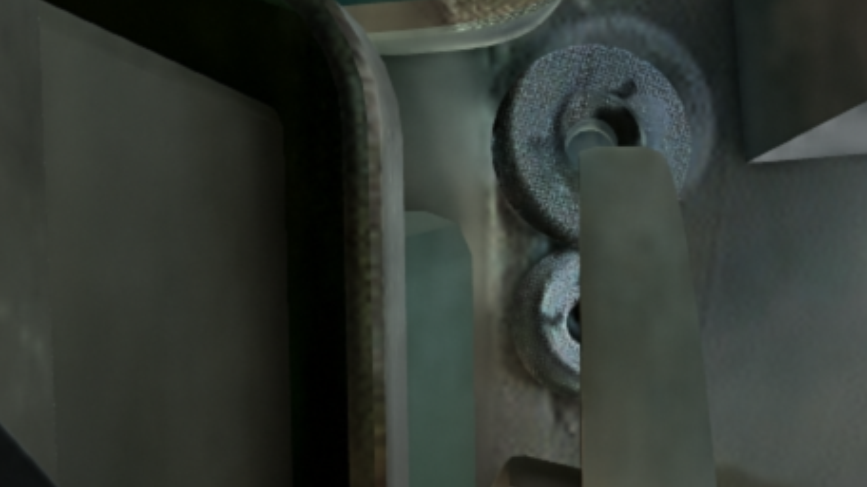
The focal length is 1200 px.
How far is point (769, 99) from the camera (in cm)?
73.0
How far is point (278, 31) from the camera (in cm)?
35.1
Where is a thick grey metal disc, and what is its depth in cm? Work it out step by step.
Location: (540, 99)
Edge pixels: (498, 182), (676, 92)
Size in the image = sqrt((676 - 498)^2 + (182 - 92)^2) = 199 px
True size ≈ 13.0 cm
Depth = focal length * true size / size in the image = 1200 * 13.0 / 199 = 78.4 cm
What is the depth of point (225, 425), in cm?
29.2
